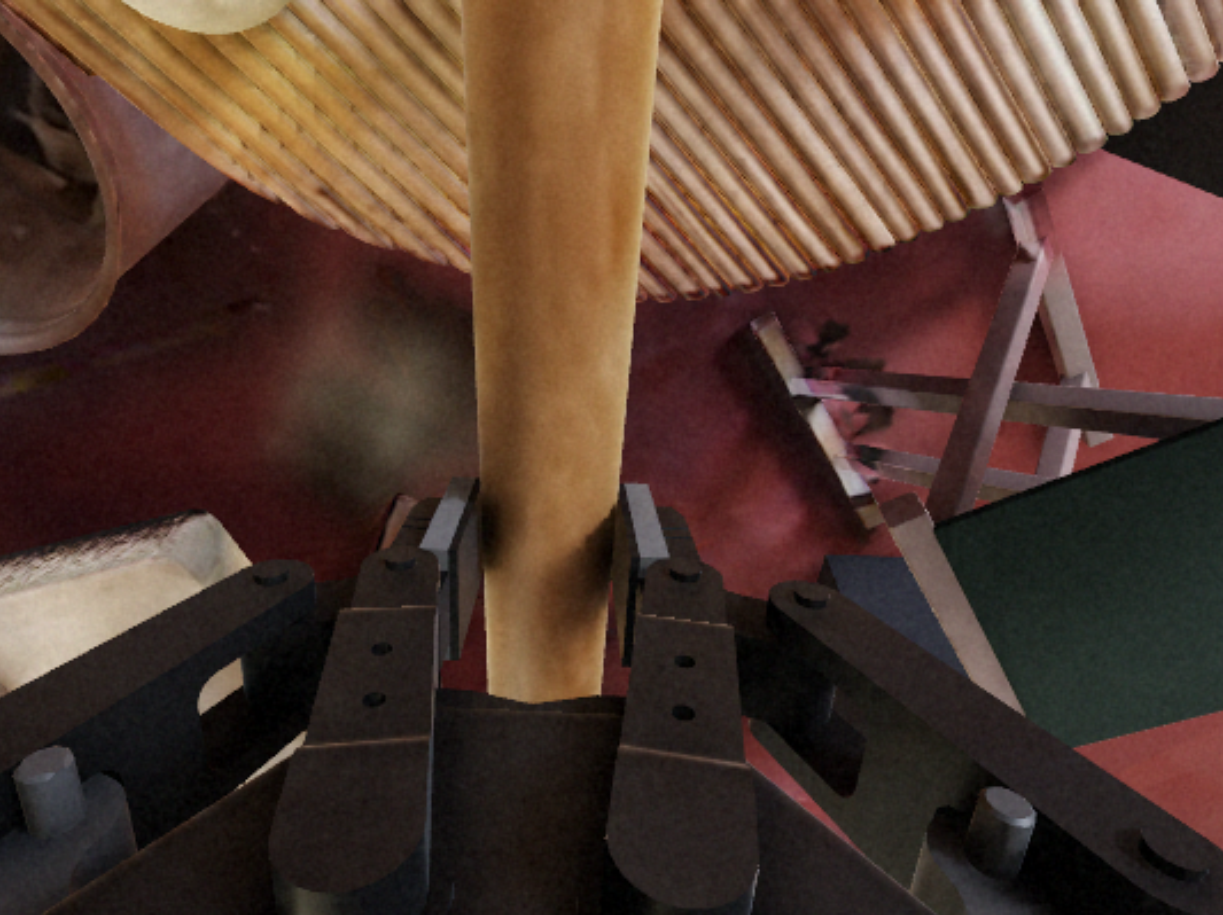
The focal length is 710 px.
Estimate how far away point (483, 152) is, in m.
0.103
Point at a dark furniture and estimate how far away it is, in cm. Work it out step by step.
Pixel: (1079, 652)
Opposite edges: (910, 570), (1214, 396)
Span in the image = √((1214 - 910)² + (570 - 396)²) = 350 px
Real span ≈ 20.5 cm
Distance from the camera = focal length · real span / span in the image = 710 · 20.5 / 350 = 41.6 cm
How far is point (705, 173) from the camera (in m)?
0.241
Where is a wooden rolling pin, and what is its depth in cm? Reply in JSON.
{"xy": [538, 333], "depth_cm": 11.3}
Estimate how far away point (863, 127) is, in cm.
22.9
